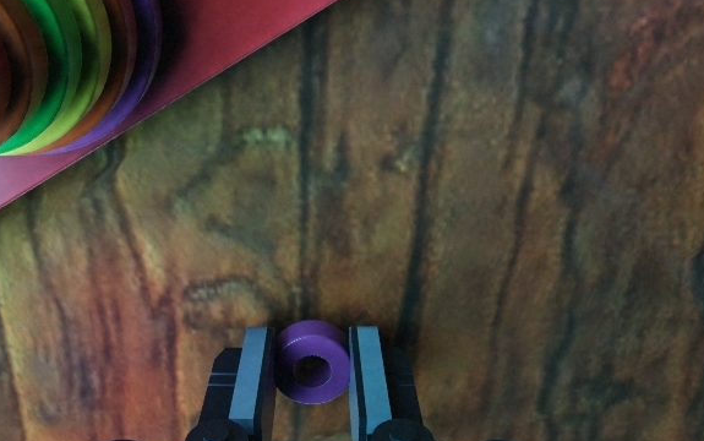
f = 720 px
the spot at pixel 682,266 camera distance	18.7 cm.
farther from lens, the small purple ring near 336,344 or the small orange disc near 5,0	The small purple ring.
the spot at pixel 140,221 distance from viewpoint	17.4 cm.
